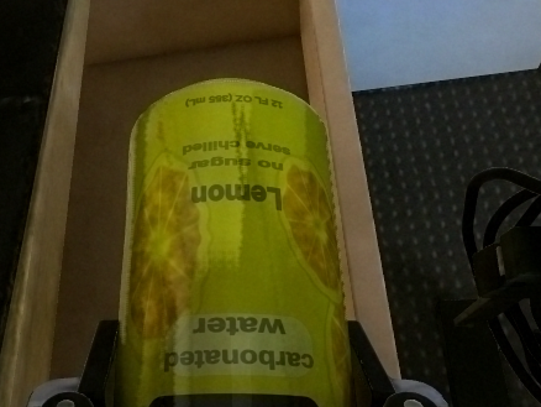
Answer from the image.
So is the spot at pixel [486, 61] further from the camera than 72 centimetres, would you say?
yes
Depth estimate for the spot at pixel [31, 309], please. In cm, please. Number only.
18.3
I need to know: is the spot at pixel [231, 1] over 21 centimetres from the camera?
yes
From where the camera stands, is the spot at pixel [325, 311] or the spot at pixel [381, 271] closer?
spot at pixel [325, 311]
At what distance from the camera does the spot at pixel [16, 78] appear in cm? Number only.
22.1
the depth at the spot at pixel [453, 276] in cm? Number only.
96.0
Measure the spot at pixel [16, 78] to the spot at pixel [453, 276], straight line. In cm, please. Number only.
85.8
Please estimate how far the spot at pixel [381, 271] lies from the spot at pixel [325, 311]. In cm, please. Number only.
8.8
